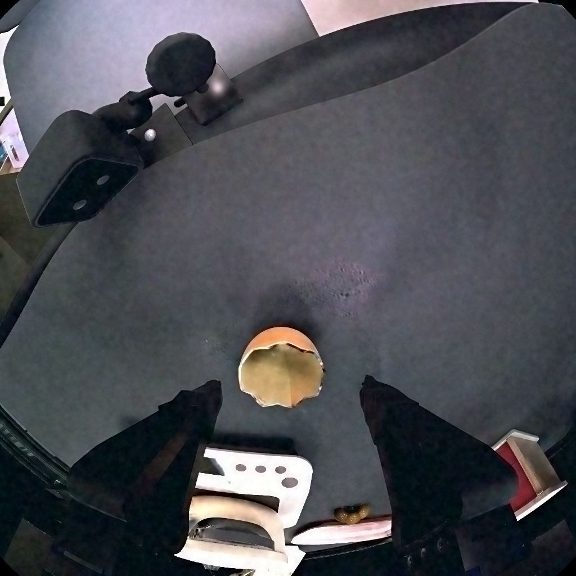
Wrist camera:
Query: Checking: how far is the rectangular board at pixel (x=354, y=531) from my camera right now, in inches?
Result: Close to 13.6 inches.
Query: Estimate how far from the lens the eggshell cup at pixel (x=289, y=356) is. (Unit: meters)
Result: The eggshell cup at pixel (x=289, y=356) sits about 0.154 meters away.
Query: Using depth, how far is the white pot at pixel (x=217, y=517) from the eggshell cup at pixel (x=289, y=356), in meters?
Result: Around 0.153 meters, point to point.
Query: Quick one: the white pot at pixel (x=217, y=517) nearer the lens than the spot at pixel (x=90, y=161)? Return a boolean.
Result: false
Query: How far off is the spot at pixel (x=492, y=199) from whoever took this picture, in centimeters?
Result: Somewhere near 12.0 centimeters.
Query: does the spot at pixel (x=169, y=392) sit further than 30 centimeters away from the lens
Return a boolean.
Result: false
